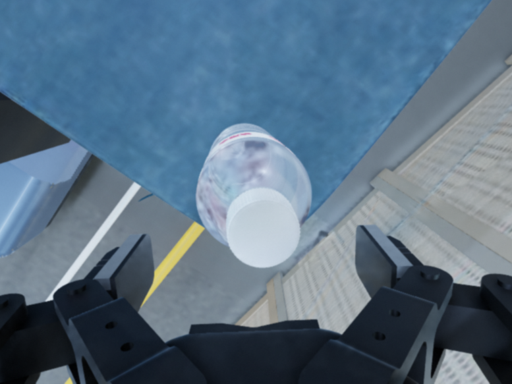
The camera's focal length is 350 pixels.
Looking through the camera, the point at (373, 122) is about 34.6 cm away.
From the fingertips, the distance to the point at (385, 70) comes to 25.6 cm.
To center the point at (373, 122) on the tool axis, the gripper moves 12.1 cm right and 3.3 cm up.
